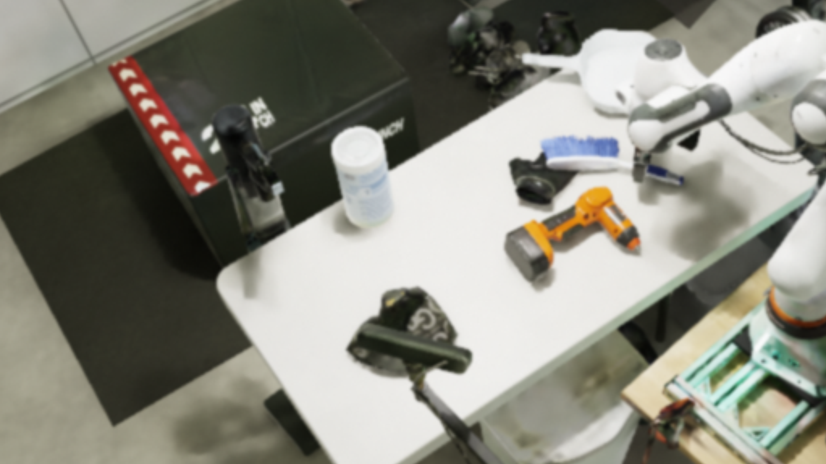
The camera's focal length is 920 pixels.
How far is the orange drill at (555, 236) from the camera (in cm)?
191.2
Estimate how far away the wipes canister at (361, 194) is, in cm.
196.9
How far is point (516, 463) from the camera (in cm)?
198.8
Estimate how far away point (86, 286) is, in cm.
309.3
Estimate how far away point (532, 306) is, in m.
1.882
